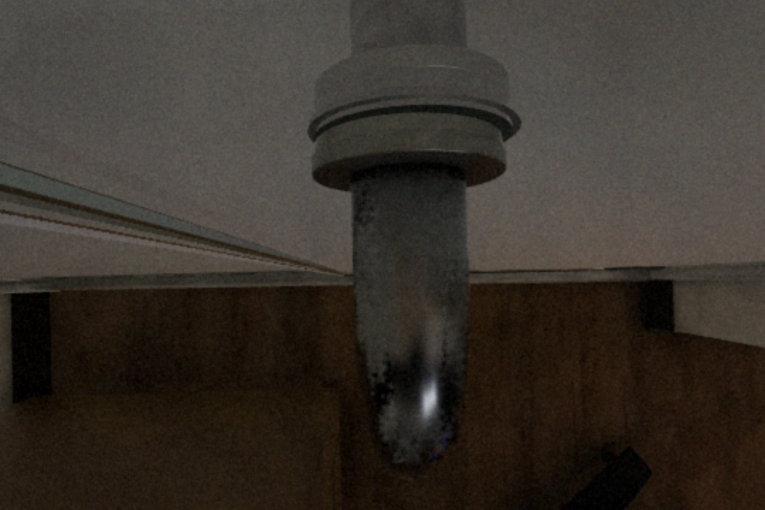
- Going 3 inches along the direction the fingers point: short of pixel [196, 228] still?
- yes
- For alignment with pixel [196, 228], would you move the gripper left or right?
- left
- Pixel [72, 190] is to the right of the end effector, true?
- no
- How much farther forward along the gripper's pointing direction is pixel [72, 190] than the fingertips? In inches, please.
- 1.6 inches
